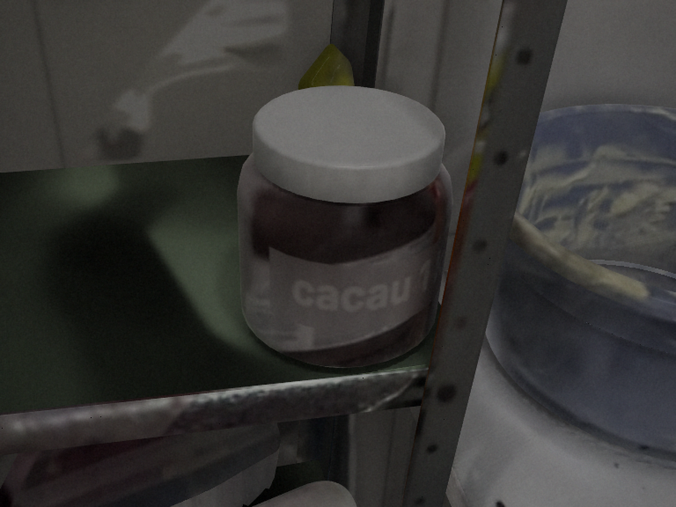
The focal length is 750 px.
[INFO] the grey metal shelf rack seen at [465, 286] camera distance: 38 cm
[INFO] depth at the brown jar seen at [355, 300]: 37 cm
[INFO] distance to point [152, 446] minus distance to point [388, 246]: 35 cm
[INFO] point [269, 330] z distance from camera: 40 cm
